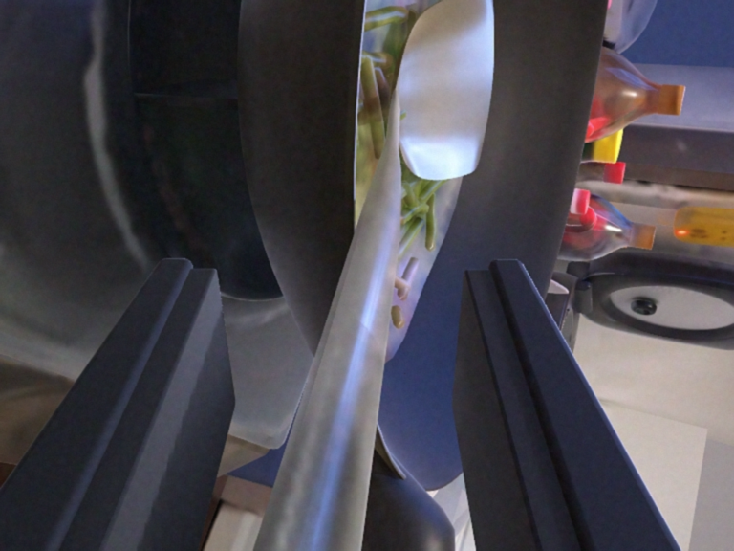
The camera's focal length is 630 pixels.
What is the depth value of the steel spatula near (x=452, y=86)?
1. 21 cm 2. 12 cm 3. 36 cm
3
What is the depth value of the point at (x=22, y=446)?
1. 55 cm 2. 29 cm 3. 15 cm
2
What is the depth value of the point at (x=591, y=278)?
1. 104 cm 2. 11 cm 3. 50 cm 4. 24 cm
1
What is the depth value of the point at (x=399, y=507)?
1. 41 cm 2. 11 cm 3. 21 cm 4. 5 cm
3
What is the depth value of the point at (x=182, y=112)?
1. 6 cm 2. 59 cm 3. 13 cm 4. 27 cm
4
What is the depth value of the point at (x=124, y=235)?
1. 48 cm 2. 88 cm 3. 26 cm
3
Which is farther from the spot the photo was taken from, the point at (x=421, y=256) or the point at (x=17, y=180)?
1. the point at (x=17, y=180) 2. the point at (x=421, y=256)
2
